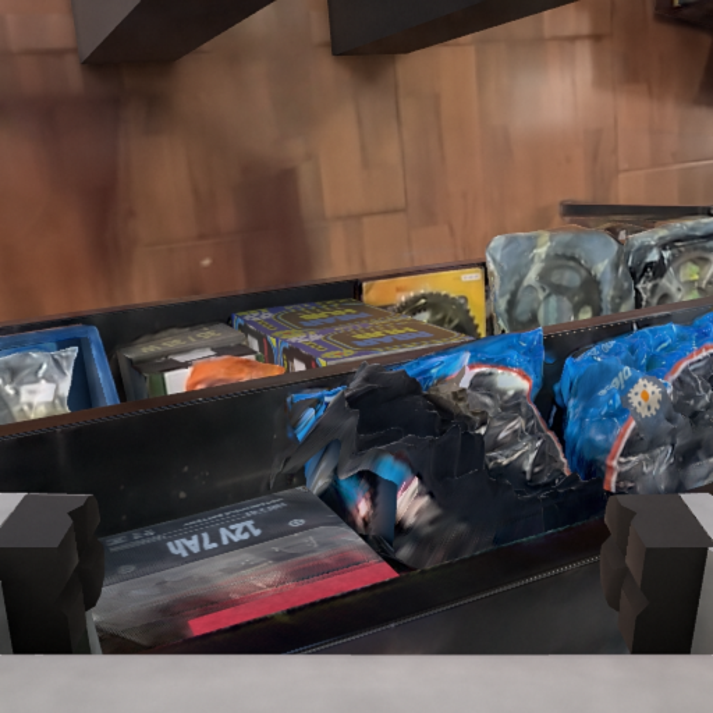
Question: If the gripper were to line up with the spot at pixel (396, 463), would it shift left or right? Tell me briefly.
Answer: Right, no doubt.

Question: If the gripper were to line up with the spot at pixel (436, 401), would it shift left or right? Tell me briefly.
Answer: Right, no doubt.

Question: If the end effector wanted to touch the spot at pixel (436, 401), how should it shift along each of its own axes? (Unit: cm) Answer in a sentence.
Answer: The gripper should go 5.5 cm to the right, 15.4 cm down and 40.7 cm forward.

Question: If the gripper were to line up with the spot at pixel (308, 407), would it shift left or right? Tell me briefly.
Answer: Left, no doubt.

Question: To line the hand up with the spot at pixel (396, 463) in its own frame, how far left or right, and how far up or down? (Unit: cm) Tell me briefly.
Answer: Move 2.5 cm to the right and 17.2 cm down.

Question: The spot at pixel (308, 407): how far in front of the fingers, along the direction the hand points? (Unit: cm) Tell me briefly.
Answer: Still 39.9 cm.

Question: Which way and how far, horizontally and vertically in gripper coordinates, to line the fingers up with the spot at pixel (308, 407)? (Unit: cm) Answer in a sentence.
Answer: The gripper should go 3.1 cm to the left and 15.5 cm down.

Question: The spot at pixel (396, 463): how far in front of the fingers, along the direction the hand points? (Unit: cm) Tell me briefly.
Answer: Approx. 35.3 cm.

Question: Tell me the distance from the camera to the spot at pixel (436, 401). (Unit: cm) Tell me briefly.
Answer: Its depth is about 56.8 cm.

